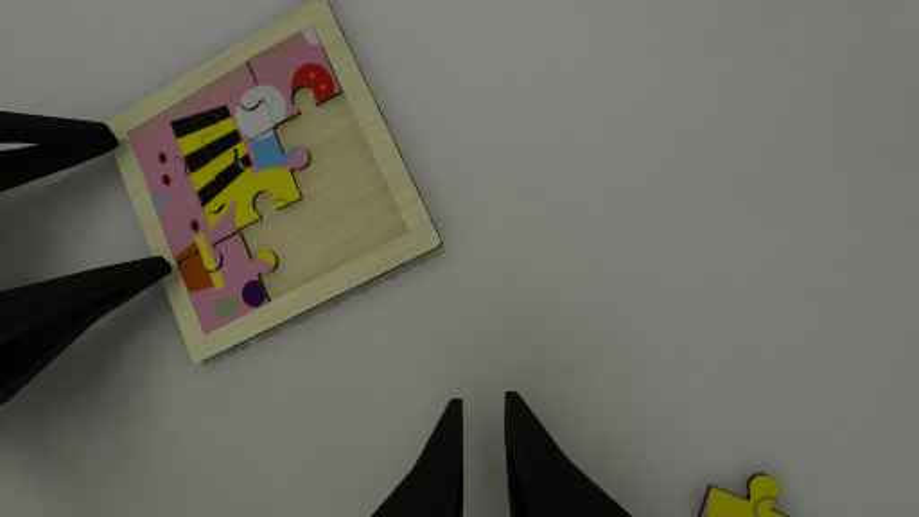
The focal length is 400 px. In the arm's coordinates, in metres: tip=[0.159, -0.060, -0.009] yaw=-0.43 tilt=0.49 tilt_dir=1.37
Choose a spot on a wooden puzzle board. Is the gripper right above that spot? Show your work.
Wooden puzzle board: at (356, 194)
Spot straight below the gripper: (492, 382)
Gap right in the image ≈ -0.049 m
Gap up in the image ≈ 0.069 m
Image right, in the arm's axes = (cos(yaw), sin(yaw)) = (cos(-0.43), sin(-0.43)) = (0.909, -0.417)
Image up, in the arm's axes = (-sin(yaw), cos(yaw)) = (0.417, 0.909)
Move = gap right × image right + gap up × image up = -0.049 × (0.909, -0.417) + 0.069 × (0.417, 0.909) = (-0.016, 0.083) m
Target = tip + move = (0.159, -0.060) + (-0.016, 0.083) = (0.143, 0.023) m
Length of the move = √((-0.016)² + 0.083²) = 0.085 m
Lined up (within 0.02 m)? 0.085 ≥ 0.02, so no
